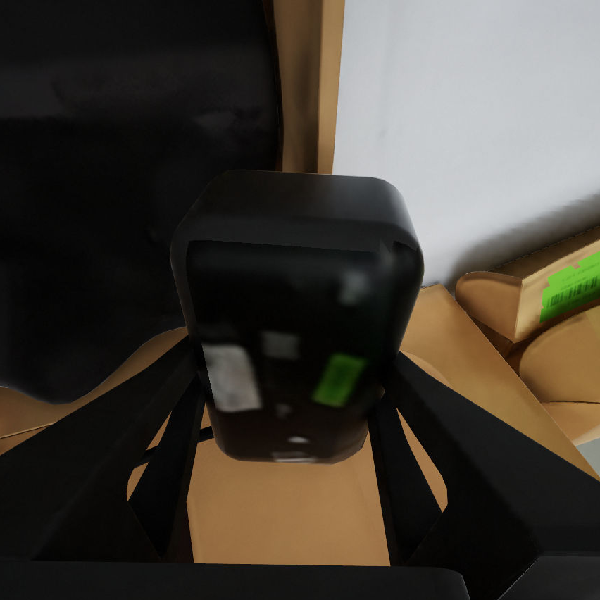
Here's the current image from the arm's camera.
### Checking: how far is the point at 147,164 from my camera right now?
13.9 cm

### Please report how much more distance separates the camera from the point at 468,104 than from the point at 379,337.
11.9 cm

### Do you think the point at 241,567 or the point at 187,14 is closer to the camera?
The point at 241,567

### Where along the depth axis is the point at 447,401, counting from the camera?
7.3 cm

